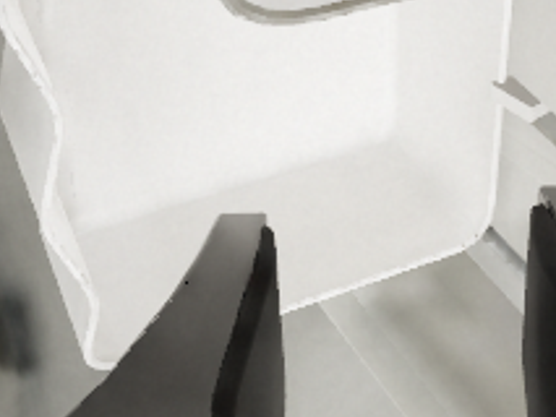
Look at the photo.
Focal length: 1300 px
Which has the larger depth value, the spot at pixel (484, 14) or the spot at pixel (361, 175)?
The spot at pixel (361, 175)
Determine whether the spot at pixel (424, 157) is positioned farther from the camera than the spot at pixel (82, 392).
No
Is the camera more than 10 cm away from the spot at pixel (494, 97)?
Yes
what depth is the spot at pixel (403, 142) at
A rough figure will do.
28 cm
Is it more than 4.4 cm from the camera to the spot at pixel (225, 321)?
Yes
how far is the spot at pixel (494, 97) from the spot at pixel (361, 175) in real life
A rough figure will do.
5 cm
